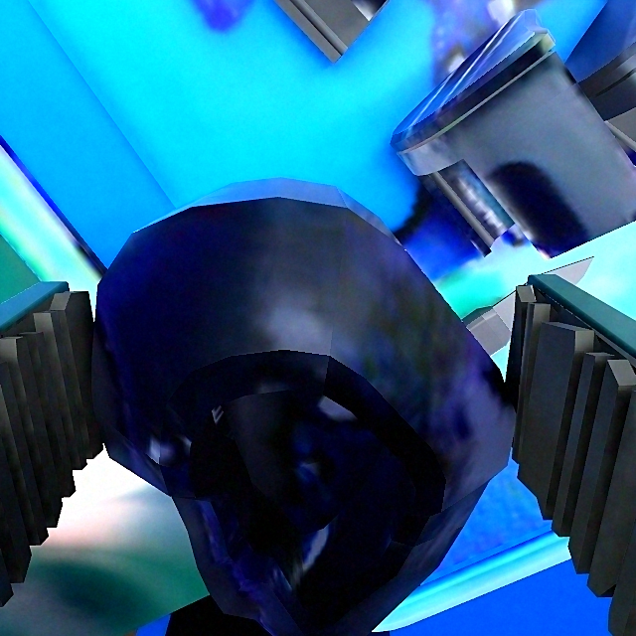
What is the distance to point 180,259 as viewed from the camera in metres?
0.061

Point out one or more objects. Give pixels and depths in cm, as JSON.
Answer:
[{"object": "housing", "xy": [508, 110], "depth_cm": 13.6}]

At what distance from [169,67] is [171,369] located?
0.493ft

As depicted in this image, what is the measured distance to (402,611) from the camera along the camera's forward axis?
18.0 centimetres

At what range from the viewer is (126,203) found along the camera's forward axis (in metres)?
0.161

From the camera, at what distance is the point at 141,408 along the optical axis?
0.231ft

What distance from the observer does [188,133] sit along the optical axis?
18.5 centimetres

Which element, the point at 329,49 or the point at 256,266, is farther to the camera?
the point at 329,49

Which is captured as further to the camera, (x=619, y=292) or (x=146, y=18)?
(x=619, y=292)

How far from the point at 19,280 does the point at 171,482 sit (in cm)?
17.2

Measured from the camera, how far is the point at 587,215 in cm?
14.6

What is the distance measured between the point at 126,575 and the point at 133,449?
237mm

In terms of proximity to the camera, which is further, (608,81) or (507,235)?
(507,235)

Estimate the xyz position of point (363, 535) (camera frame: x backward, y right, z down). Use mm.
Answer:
(-83, 7, 34)

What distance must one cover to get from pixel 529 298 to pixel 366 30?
138 millimetres

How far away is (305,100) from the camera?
0.594 ft

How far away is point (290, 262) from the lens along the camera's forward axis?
0.060 metres

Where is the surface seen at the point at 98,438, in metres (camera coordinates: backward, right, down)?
(-0.078, -0.032, 0.018)
